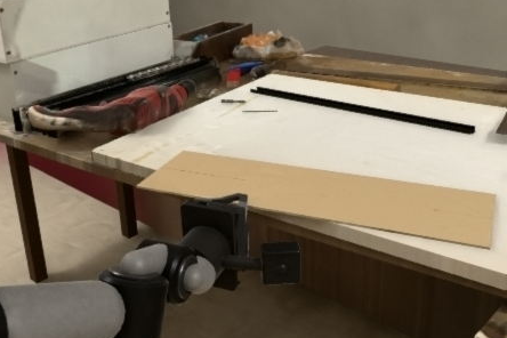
Question: Tell me how far into the scene the plastic bag seen at (266, 46) sits, measured from the camera. I need it in centimeters.
Answer: 155.9 centimetres.

Question: Please tell me how long the plastic bag seen at (266, 46) is. I need it in centimeters.
Answer: 15.4 centimetres.

Question: Compare the depth of the thin rectangular board seen at (212, 176) and the black drawer slide seen at (355, 107). Which is farther?
Answer: The black drawer slide.

